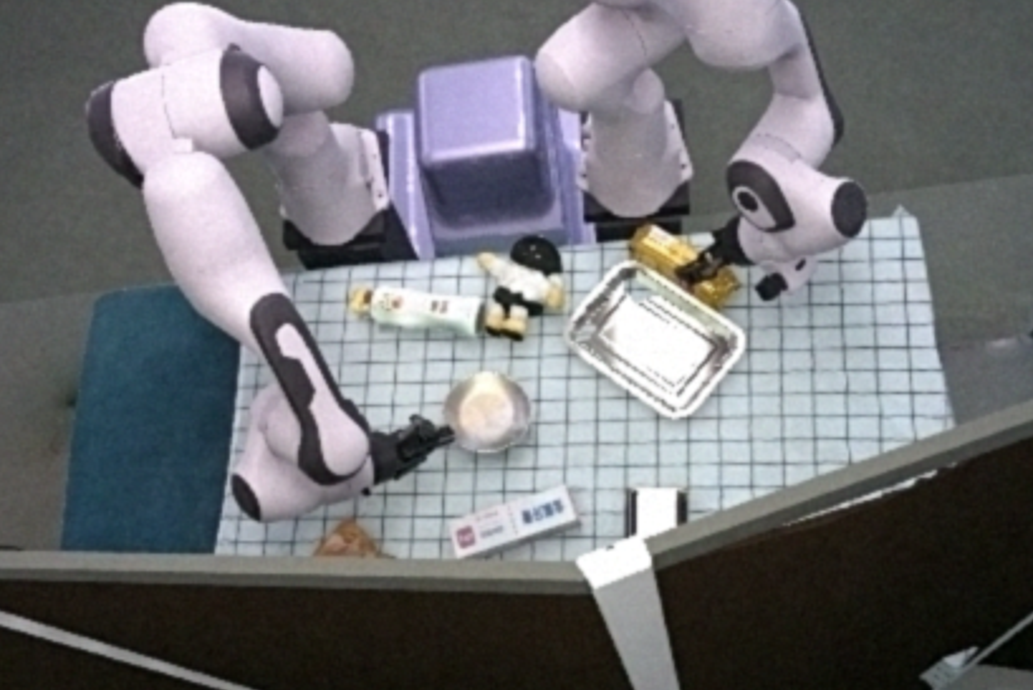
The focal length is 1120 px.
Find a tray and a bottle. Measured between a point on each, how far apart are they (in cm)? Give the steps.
Tray: pixel (710, 342), depth ≈ 171.5 cm
Bottle: pixel (445, 319), depth ≈ 173.8 cm
Difference in the image plane ≈ 40.9 cm
Depth difference = 173.8 - 171.5 = 2.3 cm
Total distance = sqrt(difference in the image plane^2 + depth difference^2) = sqrt(40.9^2 + 2.3^2) = 41.0 cm
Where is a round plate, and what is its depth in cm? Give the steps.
Position in the image: (493, 423)
Opposite edges: (441, 411), (530, 411)
Apparent size = 530 - 441 = 89 px
Real size ≈ 13.2 cm
Depth = focal length * real size / apparent size = 1120 * 13.2 / 89 = 166.1 cm
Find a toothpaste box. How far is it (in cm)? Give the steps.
Position in the image: (508, 521)
Opposite edges: (455, 543), (575, 505)
Apparent size = sqrt((575 - 455)^2 + (543 - 505)^2) = 126 px
Real size ≈ 18.3 cm
Depth = focal length * real size / apparent size = 1120 * 18.3 / 126 = 162.7 cm
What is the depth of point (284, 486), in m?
1.429
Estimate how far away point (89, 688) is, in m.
1.112
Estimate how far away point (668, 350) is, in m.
1.721
